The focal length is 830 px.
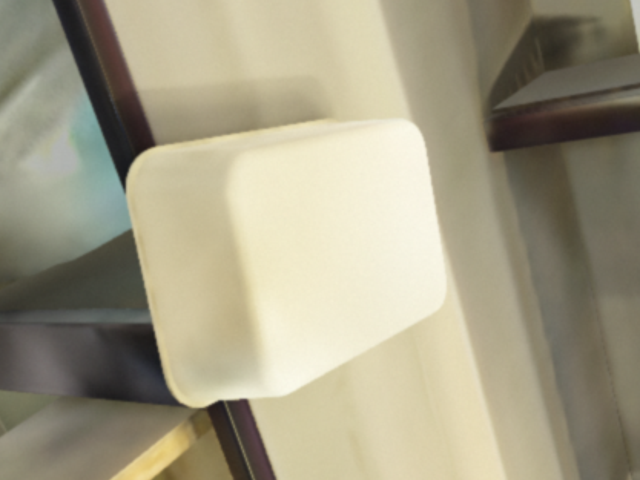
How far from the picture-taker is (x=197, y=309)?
449mm

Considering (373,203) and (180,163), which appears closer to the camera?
(180,163)

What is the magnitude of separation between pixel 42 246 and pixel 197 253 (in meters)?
0.372

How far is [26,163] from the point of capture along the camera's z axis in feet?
2.469

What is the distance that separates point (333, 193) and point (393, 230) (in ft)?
0.216

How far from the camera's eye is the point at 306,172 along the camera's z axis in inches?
18.44

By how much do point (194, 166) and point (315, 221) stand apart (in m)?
0.078

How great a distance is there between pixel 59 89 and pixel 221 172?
42.4 cm

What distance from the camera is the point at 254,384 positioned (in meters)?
0.442

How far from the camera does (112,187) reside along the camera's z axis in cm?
82.8

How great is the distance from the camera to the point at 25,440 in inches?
23.22

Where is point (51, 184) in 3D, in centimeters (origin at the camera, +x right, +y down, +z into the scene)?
(-25.2, -5.2, 77.1)

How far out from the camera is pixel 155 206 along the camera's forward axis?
45.0 cm

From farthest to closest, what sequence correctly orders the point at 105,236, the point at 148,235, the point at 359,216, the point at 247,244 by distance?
the point at 105,236 → the point at 359,216 → the point at 148,235 → the point at 247,244

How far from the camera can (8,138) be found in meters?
0.740

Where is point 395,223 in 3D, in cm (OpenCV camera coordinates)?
(4.8, -1.1, 53.8)

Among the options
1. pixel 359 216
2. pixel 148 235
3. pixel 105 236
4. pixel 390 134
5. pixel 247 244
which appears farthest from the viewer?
pixel 105 236

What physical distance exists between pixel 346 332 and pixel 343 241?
5.3cm

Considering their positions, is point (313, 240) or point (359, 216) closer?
point (313, 240)

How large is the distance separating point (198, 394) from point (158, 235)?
9.5 cm

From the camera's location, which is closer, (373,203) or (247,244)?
(247,244)

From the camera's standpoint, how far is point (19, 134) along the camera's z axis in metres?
0.748

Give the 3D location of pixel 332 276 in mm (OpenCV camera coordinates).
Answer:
(7, 21, 481)
